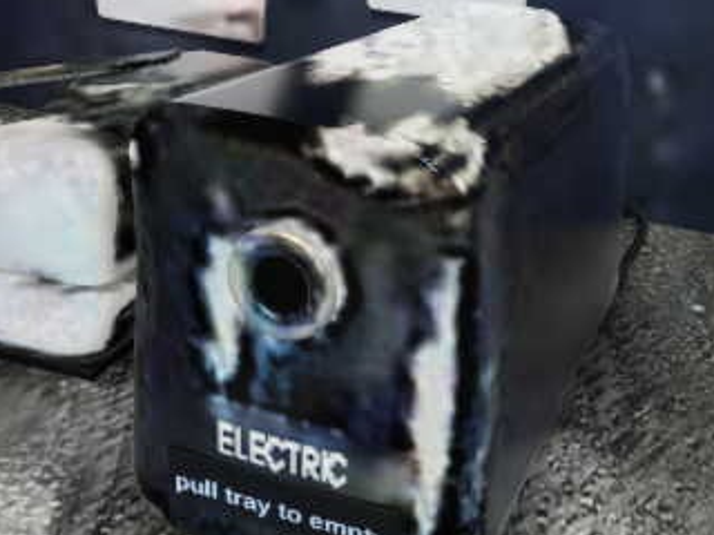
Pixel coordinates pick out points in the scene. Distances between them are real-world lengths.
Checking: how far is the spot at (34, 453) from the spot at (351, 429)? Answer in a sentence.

Between the spot at (34, 453) and the spot at (351, 429), the distance is 10.4cm.

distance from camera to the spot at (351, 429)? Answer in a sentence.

The spot at (351, 429) appears at a camera distance of 18.2cm.

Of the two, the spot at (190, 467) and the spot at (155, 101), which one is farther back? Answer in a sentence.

Between the spot at (190, 467) and the spot at (155, 101), the more distant from the lens is the spot at (155, 101).

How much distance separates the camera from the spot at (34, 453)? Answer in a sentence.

The spot at (34, 453) is at a depth of 24.8cm.

